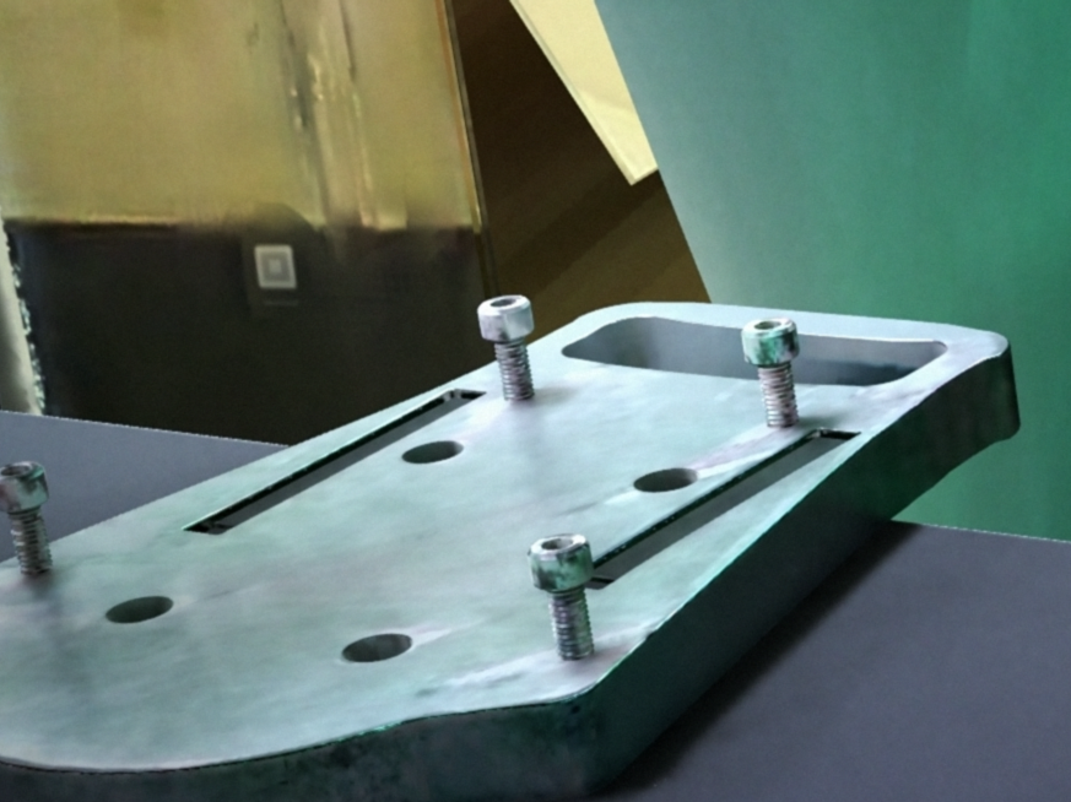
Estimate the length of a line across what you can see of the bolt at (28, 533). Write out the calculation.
Actual span ~ 2.6 cm
Opposite edges: (14, 463), (37, 573)
Span in pixels = sqrt((37 - 14)**2 + (573 - 463)**2) = 112 px
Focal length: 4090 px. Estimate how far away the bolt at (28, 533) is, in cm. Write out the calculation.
Distance from the camera = focal length * actual span / span in pixels = 4090 * 2.6 / 112 = 94.9 cm
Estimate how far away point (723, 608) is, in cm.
86.4
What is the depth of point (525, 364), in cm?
99.1
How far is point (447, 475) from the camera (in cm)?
94.8
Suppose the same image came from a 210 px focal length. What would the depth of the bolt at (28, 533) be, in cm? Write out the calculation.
Distance from the camera = focal length * actual span / span in pixels = 210 * 2.6 / 112 = 4.9 cm
